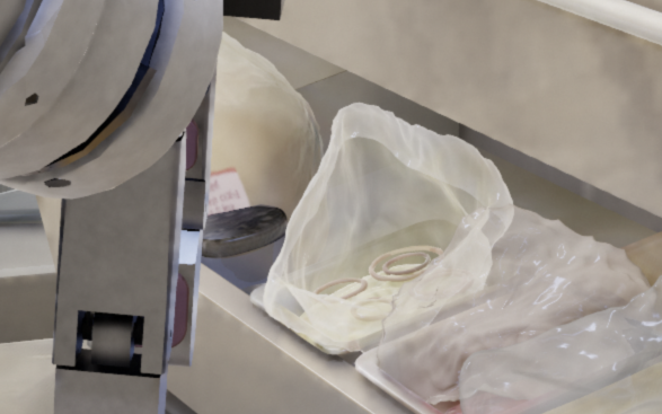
Prompt: Which of the point at (x=243, y=345) or the point at (x=558, y=164) is the shorter distance from the camera? Return JSON.
Response: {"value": "point at (x=558, y=164)"}

Prompt: If I drew a straight line from the point at (x=195, y=27) to the point at (x=558, y=164), how long would it be? I need it in m. Round it. Return JSON.
Response: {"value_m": 0.9}

Prompt: how far away is the point at (x=146, y=47) from the camera in this shot
I need it in m. Round it. Return JSON.
Response: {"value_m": 0.7}

